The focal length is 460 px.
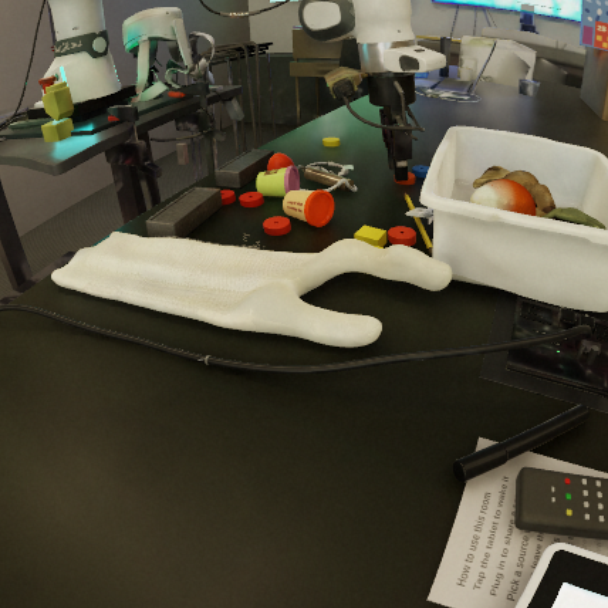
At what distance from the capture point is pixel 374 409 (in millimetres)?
358

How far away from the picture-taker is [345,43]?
218.6 cm

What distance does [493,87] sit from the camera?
5.605ft

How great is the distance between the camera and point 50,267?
1567 millimetres

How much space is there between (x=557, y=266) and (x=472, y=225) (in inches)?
4.01

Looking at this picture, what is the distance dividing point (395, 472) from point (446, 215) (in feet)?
0.851

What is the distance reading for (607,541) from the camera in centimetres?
23.9

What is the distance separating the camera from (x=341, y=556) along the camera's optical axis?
0.259m

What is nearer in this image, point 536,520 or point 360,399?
point 536,520

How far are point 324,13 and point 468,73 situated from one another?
1443mm

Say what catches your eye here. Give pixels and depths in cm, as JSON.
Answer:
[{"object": "black pen", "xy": [497, 453], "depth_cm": 29.3}, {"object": "black cable", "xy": [381, 361], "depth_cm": 35.2}]

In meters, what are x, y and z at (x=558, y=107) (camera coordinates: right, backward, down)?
(0.964, -1.458, -0.751)

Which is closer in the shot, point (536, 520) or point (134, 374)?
point (536, 520)

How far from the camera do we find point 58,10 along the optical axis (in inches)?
27.75

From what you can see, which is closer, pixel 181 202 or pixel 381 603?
pixel 381 603

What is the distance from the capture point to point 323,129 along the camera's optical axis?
104.1cm

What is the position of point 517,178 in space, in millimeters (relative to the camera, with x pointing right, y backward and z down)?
(295, -576, -175)

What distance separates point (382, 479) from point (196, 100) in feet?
2.943
